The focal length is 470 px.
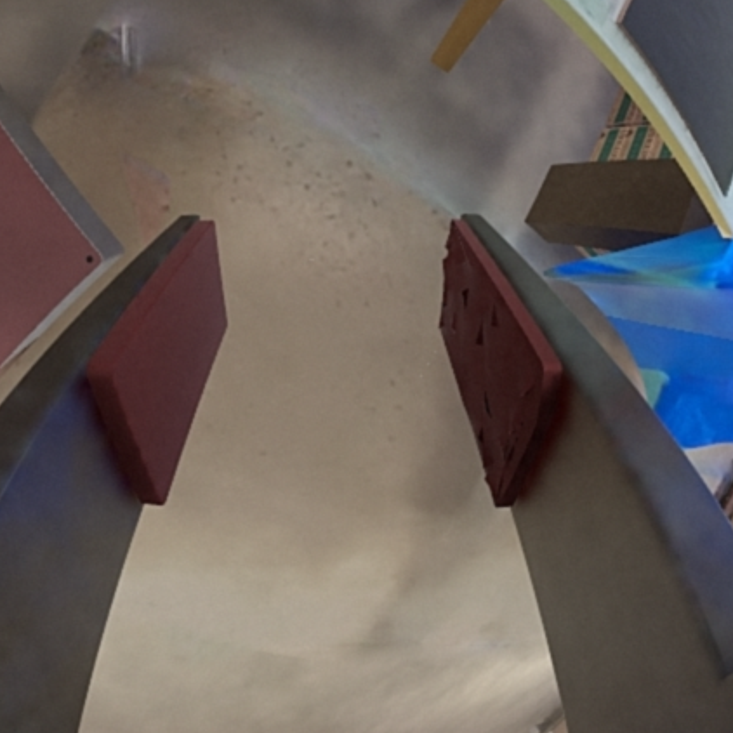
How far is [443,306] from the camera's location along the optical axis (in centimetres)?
8.1

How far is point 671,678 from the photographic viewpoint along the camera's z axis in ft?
0.067

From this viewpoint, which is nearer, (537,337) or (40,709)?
(40,709)

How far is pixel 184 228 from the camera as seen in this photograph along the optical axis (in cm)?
6.7

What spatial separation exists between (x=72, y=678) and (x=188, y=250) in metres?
0.055

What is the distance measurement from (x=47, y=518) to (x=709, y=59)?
63.3 cm

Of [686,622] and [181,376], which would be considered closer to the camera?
[686,622]

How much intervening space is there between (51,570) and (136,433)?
0.057 ft

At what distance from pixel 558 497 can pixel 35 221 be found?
83.9 centimetres

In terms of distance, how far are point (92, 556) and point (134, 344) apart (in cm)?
2.2

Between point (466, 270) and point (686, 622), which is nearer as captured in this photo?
point (686, 622)

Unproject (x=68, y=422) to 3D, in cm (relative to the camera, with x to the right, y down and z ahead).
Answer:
(-2.6, 0.5, 3.5)

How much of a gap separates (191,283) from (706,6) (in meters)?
0.648

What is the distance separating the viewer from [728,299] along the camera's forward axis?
677mm

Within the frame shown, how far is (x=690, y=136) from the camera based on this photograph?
14.40 inches

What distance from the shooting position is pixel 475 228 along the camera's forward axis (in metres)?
0.069

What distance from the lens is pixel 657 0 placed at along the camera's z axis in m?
0.300

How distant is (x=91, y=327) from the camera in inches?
1.67

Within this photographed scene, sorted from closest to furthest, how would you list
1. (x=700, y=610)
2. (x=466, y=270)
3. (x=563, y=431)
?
1. (x=700, y=610)
2. (x=563, y=431)
3. (x=466, y=270)

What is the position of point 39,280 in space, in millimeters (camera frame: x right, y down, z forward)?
(-550, -139, 640)

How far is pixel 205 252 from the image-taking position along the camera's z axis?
6.8cm

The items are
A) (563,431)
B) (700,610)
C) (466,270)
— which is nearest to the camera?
(700,610)

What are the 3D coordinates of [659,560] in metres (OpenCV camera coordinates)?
(0.019, 0.013, 0.025)
